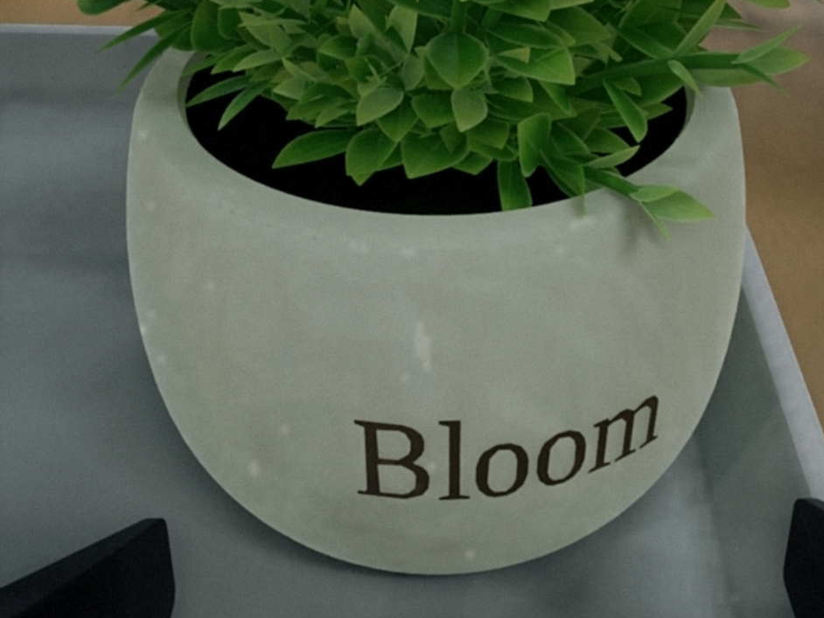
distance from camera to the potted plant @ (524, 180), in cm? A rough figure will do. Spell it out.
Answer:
Fourteen centimetres
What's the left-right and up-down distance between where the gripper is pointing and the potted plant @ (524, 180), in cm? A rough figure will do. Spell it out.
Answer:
One centimetre to the right, five centimetres up
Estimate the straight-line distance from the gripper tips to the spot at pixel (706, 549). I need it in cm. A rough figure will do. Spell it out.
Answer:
Six centimetres
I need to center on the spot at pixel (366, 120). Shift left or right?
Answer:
Left
